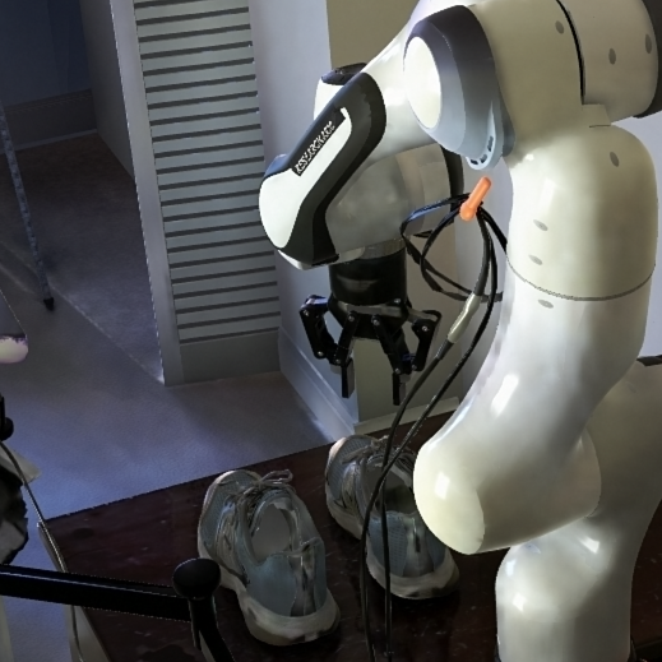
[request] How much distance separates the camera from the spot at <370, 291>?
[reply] 2.22 m
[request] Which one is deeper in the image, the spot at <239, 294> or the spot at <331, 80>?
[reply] The spot at <239, 294>
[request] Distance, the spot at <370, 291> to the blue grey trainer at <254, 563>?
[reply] 0.29 m
